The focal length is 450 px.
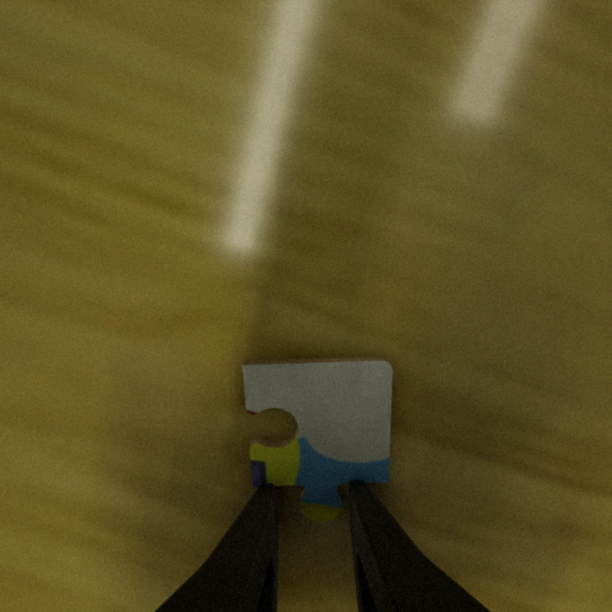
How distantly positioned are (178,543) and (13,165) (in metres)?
0.089

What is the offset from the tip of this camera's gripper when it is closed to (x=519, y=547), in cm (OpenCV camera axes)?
(5.0, 1.4, 0.6)

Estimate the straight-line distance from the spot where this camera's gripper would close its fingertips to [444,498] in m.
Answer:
0.031

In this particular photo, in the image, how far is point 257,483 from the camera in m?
0.098

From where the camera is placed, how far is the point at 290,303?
0.287 ft

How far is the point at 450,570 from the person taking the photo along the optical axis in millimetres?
111

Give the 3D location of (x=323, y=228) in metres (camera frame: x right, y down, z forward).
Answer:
(0.003, -0.014, 0.083)

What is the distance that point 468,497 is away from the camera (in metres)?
0.104

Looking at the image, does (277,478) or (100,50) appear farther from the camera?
(277,478)

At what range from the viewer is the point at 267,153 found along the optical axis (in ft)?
0.256

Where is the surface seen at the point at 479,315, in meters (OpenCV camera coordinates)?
(0.034, 0.002, 0.089)

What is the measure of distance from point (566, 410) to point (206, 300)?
0.080 metres

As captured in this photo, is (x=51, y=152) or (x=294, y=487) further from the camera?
(x=294, y=487)

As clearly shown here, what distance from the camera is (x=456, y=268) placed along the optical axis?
8.5 cm

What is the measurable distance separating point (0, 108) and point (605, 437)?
0.135m

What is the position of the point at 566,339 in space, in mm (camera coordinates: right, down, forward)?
(53, 7, 91)

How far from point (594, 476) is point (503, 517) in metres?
0.022

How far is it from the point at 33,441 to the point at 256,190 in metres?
0.073

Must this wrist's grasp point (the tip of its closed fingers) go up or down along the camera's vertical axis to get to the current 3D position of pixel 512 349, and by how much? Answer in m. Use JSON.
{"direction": "up", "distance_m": 0.036}

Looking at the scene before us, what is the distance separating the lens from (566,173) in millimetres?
80

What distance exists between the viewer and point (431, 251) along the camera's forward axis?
8.4cm

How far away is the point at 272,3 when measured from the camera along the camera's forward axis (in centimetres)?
7.1

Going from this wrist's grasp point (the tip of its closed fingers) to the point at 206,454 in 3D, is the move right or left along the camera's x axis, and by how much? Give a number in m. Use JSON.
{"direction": "left", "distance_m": 0.024}

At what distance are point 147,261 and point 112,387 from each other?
0.029 meters
